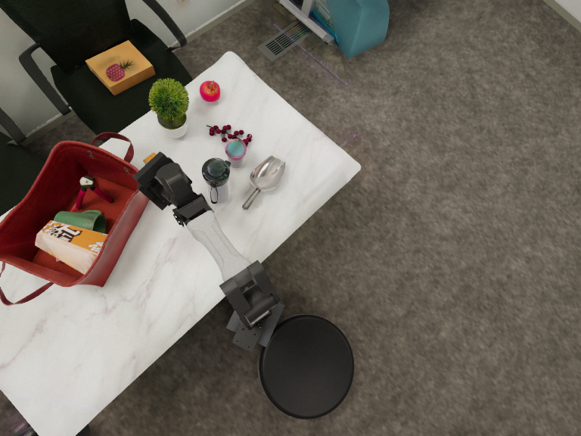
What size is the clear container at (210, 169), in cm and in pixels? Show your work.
Physical size ≈ 14.7 cm
Edges: (216, 157), (216, 203)
Size in pixels = 203 - 157 = 46 px
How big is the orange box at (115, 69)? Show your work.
Physical size ≈ 21.8 cm
Edges: (98, 78), (143, 56)
Size in pixels = sqrt((143 - 98)^2 + (78 - 56)^2) = 50 px
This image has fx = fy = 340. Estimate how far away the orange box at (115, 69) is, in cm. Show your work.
Depth = focal length * physical size / size in pixels = 340 * 21.8 / 50 = 148.2 cm
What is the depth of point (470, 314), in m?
1.947
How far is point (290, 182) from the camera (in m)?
1.215
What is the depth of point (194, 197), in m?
0.810
